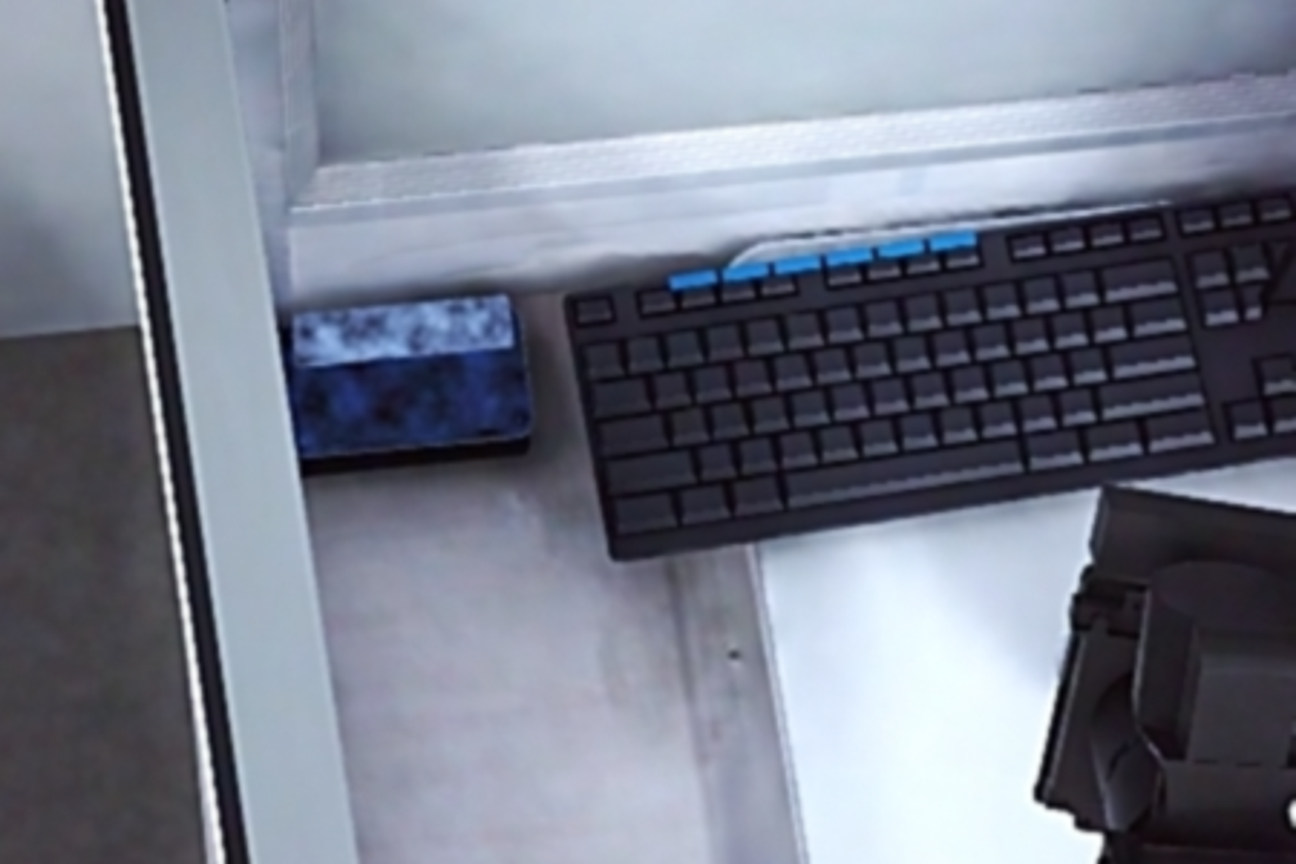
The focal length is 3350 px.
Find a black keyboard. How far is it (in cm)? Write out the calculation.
Location: (1072, 349)
Endpoints: (927, 239), (970, 509)
Span in the image = √((970 − 927)² + (509 − 239)²) = 273 px
Actual span ≈ 13.1 cm
Depth = focal length × actual span / span in the image = 3350 × 13.1 / 273 = 160.8 cm
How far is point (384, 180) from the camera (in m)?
1.465
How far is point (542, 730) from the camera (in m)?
1.537
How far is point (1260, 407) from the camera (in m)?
1.529
